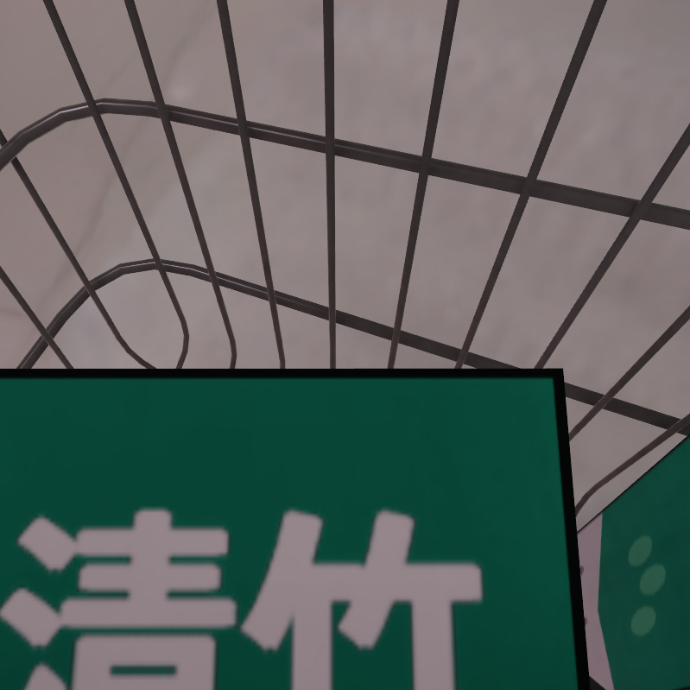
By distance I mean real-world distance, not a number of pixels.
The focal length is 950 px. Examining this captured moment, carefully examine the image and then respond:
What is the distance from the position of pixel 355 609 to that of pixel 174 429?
0.068 feet

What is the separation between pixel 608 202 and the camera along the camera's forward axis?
0.22 metres

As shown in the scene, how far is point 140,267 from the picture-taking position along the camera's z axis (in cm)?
35.8

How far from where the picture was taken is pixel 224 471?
77 millimetres

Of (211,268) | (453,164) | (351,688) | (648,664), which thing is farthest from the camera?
(211,268)

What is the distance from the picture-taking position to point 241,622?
73 mm

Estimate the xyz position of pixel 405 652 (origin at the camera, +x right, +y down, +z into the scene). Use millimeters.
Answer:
(5, 23, 72)

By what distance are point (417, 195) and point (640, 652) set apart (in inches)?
4.77

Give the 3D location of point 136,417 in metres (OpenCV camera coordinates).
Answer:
(-0.017, 0.006, 0.078)

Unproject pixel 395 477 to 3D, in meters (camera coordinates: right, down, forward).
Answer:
(0.004, 0.011, 0.077)

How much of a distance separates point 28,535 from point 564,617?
0.139 feet

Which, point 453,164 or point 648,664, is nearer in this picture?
point 648,664

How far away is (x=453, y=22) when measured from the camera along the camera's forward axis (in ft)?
0.63

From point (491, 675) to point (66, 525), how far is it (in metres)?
0.04

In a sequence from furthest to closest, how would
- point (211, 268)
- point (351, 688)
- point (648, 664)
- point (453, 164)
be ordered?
1. point (211, 268)
2. point (453, 164)
3. point (648, 664)
4. point (351, 688)

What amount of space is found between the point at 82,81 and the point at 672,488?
0.619ft

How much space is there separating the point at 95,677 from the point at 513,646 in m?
0.03

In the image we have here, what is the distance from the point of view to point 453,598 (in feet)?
0.24

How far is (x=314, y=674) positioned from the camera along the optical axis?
0.235ft

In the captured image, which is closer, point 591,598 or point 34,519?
point 34,519

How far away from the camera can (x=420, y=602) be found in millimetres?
74

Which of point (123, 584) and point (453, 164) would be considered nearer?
point (123, 584)

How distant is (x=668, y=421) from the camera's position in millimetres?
300
